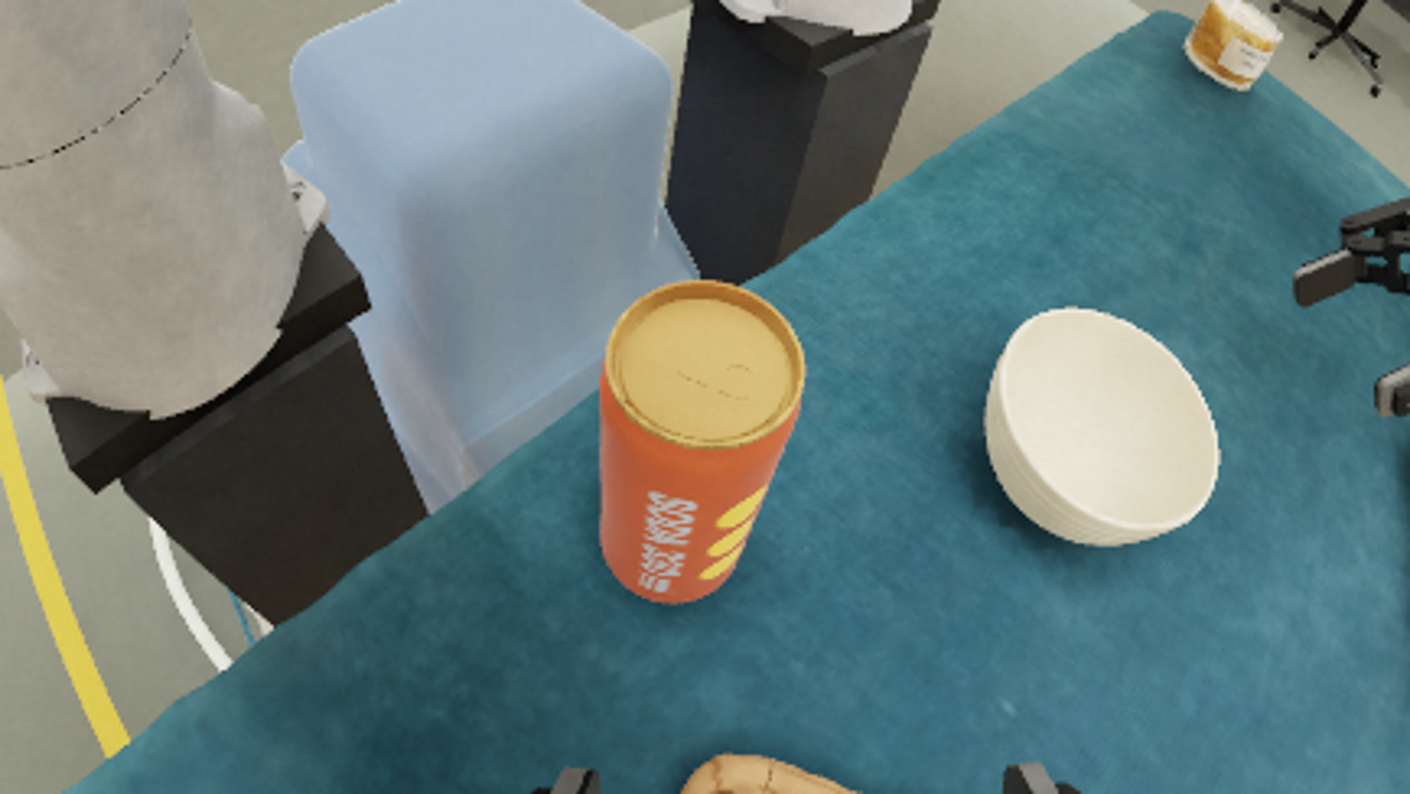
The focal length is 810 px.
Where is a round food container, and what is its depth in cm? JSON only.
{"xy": [1232, 60], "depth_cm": 67.5}
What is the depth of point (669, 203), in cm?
77.5
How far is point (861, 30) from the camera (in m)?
0.55
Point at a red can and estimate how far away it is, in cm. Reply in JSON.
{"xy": [721, 362], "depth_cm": 22.4}
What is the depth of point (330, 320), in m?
0.35
